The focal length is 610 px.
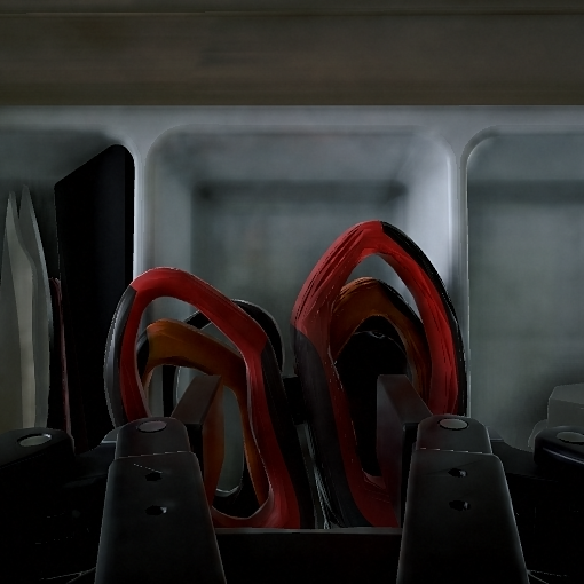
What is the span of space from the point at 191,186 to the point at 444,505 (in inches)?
6.63

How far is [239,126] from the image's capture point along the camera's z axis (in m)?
0.180

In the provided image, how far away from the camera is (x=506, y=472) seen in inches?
3.92

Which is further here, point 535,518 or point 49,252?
point 49,252

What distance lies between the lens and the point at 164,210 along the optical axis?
0.189m

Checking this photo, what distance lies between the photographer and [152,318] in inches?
7.05

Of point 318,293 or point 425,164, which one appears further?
point 425,164

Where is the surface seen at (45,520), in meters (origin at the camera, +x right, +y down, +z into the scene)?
(-0.039, 0.036, 0.097)

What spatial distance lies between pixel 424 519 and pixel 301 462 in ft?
0.298

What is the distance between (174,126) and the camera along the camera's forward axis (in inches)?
7.10

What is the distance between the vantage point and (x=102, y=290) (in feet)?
0.628

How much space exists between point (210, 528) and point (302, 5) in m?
0.119

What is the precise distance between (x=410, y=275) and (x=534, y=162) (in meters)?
0.076

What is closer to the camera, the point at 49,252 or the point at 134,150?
the point at 134,150

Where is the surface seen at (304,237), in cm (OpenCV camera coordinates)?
(0.4, -2.0, 22.4)

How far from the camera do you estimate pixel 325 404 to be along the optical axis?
15.2cm

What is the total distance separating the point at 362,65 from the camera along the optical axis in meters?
0.168

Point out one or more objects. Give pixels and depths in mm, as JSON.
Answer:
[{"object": "red handled scissors", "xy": [313, 312], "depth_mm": 151}]
